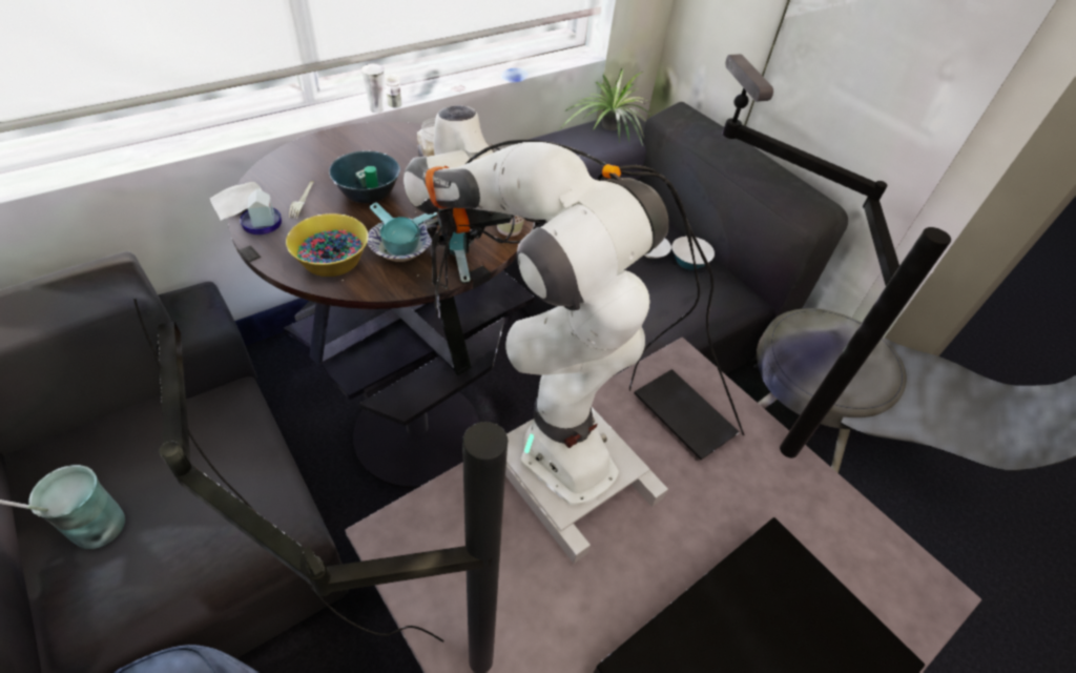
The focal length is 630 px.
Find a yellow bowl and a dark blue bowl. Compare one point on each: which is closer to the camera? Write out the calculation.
Yellow bowl: at (311, 226), depth ≈ 144.2 cm
Dark blue bowl: at (385, 174), depth ≈ 165.5 cm
Depths: 144.2 < 165.5
Closer to the camera: yellow bowl
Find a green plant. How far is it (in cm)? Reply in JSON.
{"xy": [608, 122], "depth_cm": 278.7}
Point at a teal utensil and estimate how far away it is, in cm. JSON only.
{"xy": [396, 232], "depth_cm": 148.1}
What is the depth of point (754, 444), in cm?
149.9
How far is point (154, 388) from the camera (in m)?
1.970
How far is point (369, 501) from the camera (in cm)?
220.8
